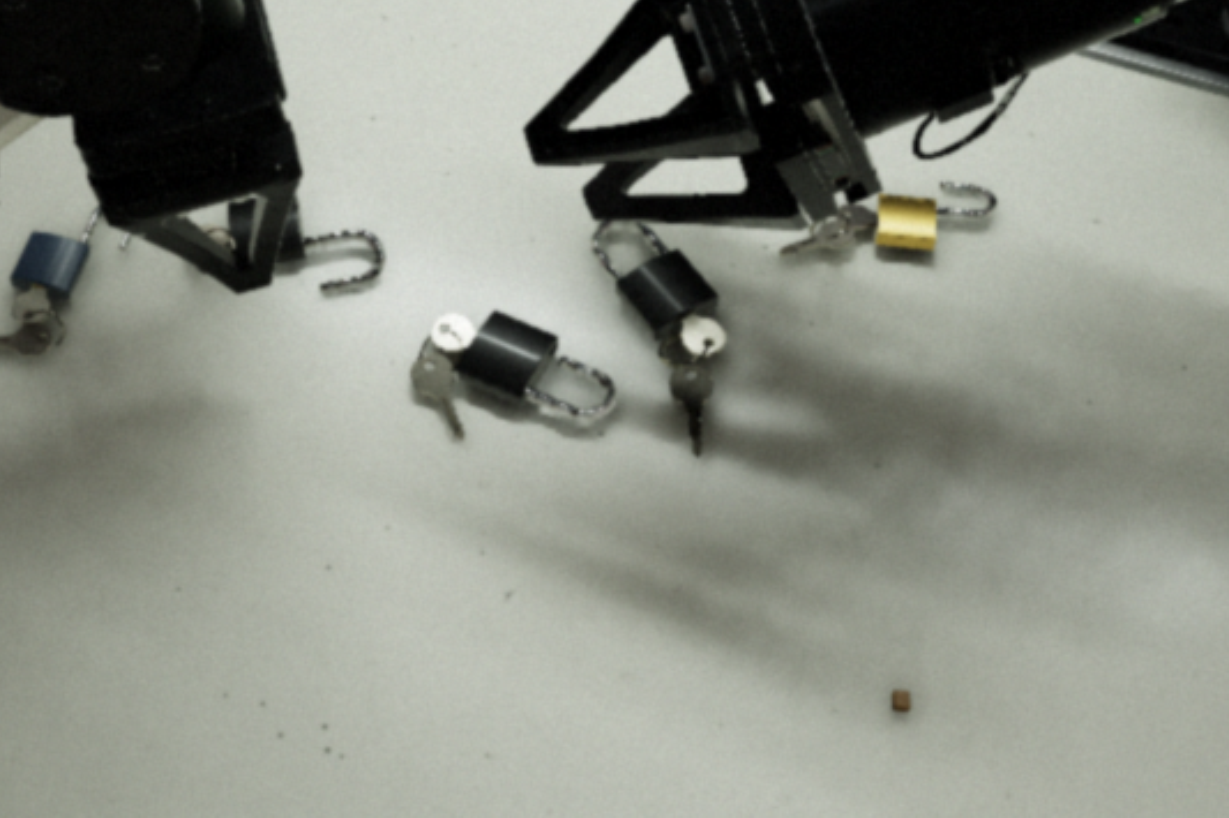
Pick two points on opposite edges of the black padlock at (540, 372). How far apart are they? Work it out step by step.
Physical span ~ 2.9 cm
Edges: (529, 400), (557, 336)
Span in the image = sqrt((557 - 529)**2 + (400 - 336)**2) = 70 px
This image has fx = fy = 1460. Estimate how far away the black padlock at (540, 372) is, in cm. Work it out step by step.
Distance from the camera = focal length * physical span / span in the image = 1460 * 2.9 / 70 = 60.5 cm
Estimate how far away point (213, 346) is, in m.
0.59
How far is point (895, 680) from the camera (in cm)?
51.2
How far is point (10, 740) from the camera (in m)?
0.51
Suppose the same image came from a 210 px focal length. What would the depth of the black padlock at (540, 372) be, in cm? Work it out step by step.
Distance from the camera = focal length * physical span / span in the image = 210 * 2.9 / 70 = 8.7 cm
